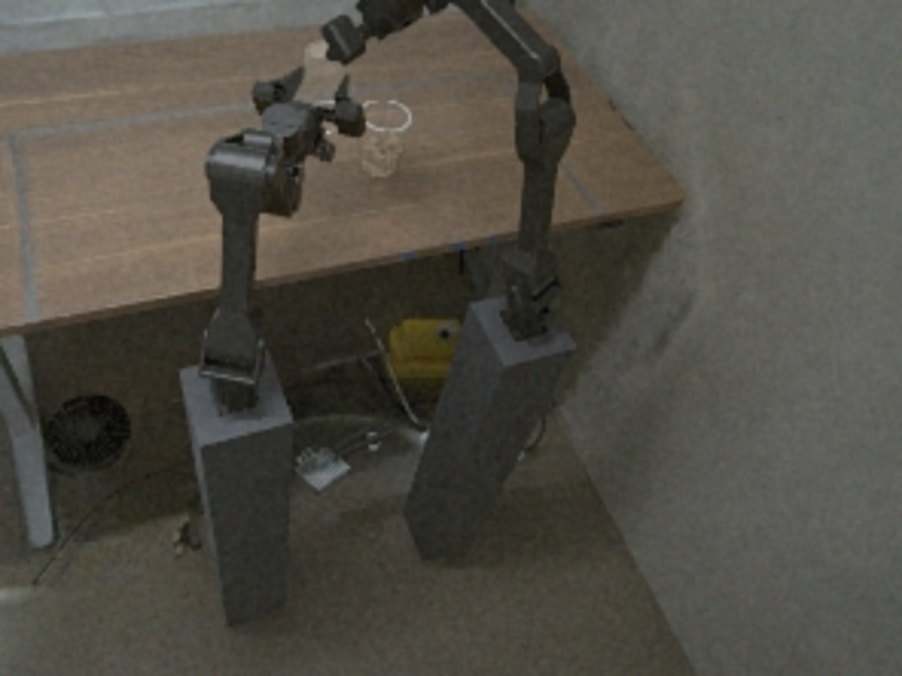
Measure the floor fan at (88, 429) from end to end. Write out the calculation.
Physical size ≈ 19.9 cm
Edges: (88, 396), (88, 471)
Apparent size = 471 − 396 = 75 px
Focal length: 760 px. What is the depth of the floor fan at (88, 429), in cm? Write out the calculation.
Depth = focal length × physical size ÷ apparent size = 760 × 19.9 ÷ 75 = 201.7 cm
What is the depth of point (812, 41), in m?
1.236
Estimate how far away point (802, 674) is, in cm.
151.3
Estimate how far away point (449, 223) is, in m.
1.430
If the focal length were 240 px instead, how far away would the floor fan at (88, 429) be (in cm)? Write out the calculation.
Depth = focal length × physical size ÷ apparent size = 240 × 19.9 ÷ 75 = 63.7 cm
